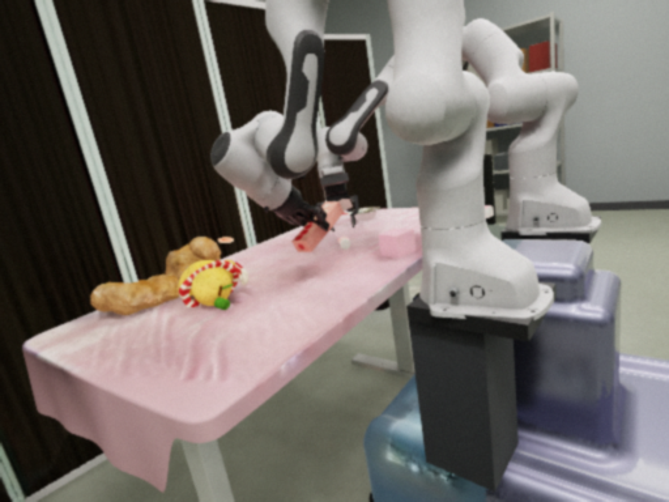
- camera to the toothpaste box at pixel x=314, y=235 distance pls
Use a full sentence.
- The range from the camera to the toothpaste box at pixel x=314, y=235 is 0.983 m.
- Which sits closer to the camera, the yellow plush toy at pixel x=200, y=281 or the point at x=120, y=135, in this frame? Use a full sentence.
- Between the point at x=120, y=135 and the yellow plush toy at pixel x=200, y=281, the nearer to the camera turns out to be the yellow plush toy at pixel x=200, y=281.
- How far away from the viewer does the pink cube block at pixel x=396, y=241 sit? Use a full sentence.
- Looking through the camera, the pink cube block at pixel x=396, y=241 is about 1.062 m away.
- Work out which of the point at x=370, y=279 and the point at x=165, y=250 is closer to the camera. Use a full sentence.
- Between the point at x=165, y=250 and the point at x=370, y=279, the nearer to the camera turns out to be the point at x=370, y=279.
